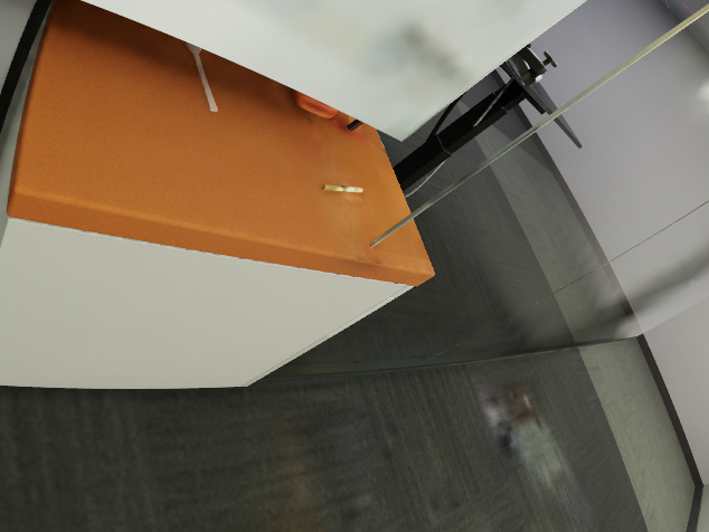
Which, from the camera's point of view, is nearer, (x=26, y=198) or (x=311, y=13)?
(x=26, y=198)

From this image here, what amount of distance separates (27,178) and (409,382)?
4.270 ft

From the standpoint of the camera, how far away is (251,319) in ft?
2.24

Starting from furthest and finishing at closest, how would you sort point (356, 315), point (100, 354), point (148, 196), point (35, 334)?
point (356, 315)
point (100, 354)
point (35, 334)
point (148, 196)

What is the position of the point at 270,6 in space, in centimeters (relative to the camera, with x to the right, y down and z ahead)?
(-7.4, -21.8, 36.5)

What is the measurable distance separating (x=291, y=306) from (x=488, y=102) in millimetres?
1274

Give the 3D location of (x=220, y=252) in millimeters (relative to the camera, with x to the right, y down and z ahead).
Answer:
(-140, -14, 494)

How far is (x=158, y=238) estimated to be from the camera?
1.435 ft

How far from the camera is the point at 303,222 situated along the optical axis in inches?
22.23

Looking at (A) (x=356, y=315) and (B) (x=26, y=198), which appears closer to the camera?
(B) (x=26, y=198)

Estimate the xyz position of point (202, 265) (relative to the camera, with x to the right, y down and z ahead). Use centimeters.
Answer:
(-16.4, 0.0, 50.8)

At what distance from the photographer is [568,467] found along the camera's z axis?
6.481ft

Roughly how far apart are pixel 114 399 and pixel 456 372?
3.984 feet

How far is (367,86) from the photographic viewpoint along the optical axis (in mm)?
490

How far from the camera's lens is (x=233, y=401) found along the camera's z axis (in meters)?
1.00

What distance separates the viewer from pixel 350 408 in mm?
1239

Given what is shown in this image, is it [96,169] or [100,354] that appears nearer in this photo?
[96,169]

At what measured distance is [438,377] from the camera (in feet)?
5.26

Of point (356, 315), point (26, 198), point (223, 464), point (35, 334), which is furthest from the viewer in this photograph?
point (223, 464)

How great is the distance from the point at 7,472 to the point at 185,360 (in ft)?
1.22

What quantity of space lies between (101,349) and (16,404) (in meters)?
0.24

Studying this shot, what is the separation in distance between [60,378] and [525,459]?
1.66 m

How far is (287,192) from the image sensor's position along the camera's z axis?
22.51 inches
